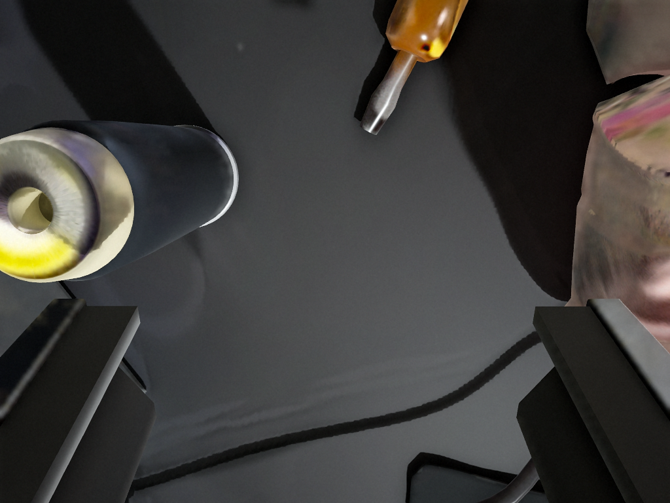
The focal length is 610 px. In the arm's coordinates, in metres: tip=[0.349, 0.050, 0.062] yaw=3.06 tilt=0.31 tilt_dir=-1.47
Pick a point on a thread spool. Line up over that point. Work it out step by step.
Thread spool: pixel (112, 206)
Spot straight below the gripper: (357, 227)
Offset right in the image ~ -0.048 m
Offset up in the image ~ 0.018 m
Image right, in the arm's axes = (cos(yaw), sin(yaw)) = (cos(3.06), sin(3.06)) = (-0.997, 0.082)
Image up, in the arm's axes = (-sin(yaw), cos(yaw)) = (-0.082, -0.997)
Move = offset right * image right + offset up * image up = -0.048 * (-0.997, 0.082) + 0.018 * (-0.082, -0.997) = (0.046, -0.022) m
Target = tip + move = (0.349, 0.050) + (0.046, -0.022) = (0.395, 0.028) m
Distance to move = sqrt(0.046**2 + (-0.022)**2) = 0.051 m
Lined up before the move (within 0.02 m)? 0.051 >= 0.02, so no
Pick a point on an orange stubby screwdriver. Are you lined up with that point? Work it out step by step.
Orange stubby screwdriver: pixel (415, 22)
Spot straight below the gripper: (357, 227)
Offset right in the image ~ 0.019 m
Offset up in the image ~ 0.071 m
Image right, in the arm's axes = (cos(yaw), sin(yaw)) = (cos(3.06), sin(3.06)) = (-0.997, 0.082)
Image up, in the arm's axes = (-sin(yaw), cos(yaw)) = (-0.082, -0.997)
Move = offset right * image right + offset up * image up = 0.019 * (-0.997, 0.082) + 0.071 * (-0.082, -0.997) = (-0.025, -0.069) m
Target = tip + move = (0.349, 0.050) + (-0.025, -0.069) = (0.324, -0.019) m
Distance to move = sqrt((-0.025)**2 + (-0.069)**2) = 0.073 m
Lined up (within 0.02 m)? 0.073 >= 0.02, so no
